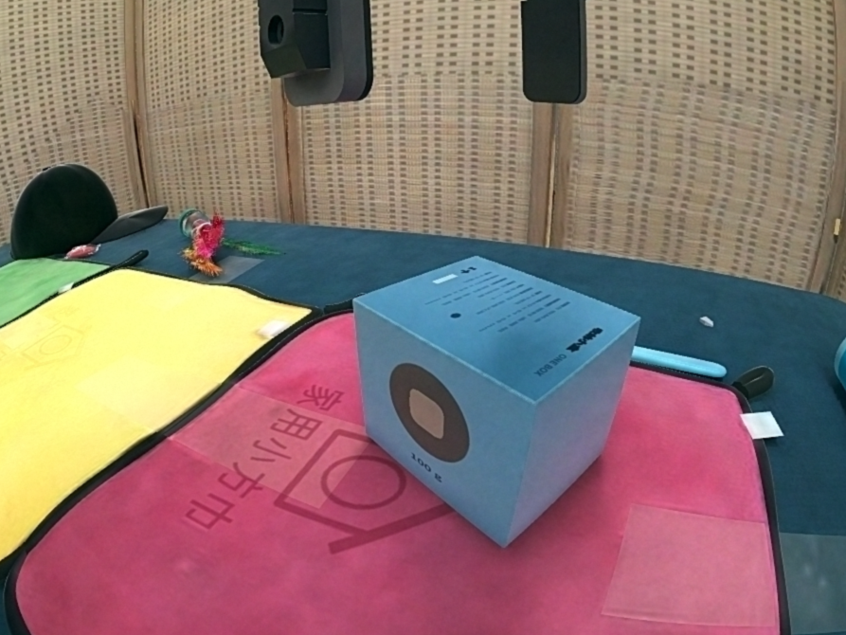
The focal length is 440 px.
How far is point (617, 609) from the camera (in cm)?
11.4
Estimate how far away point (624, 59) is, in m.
0.525
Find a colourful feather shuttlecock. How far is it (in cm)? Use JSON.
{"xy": [207, 235], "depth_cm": 45.5}
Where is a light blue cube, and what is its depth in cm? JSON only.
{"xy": [511, 401], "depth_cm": 11.6}
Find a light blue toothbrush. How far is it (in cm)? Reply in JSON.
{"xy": [672, 357], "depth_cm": 24.0}
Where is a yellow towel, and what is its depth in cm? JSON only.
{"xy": [92, 371], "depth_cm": 24.9}
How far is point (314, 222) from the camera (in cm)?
86.3
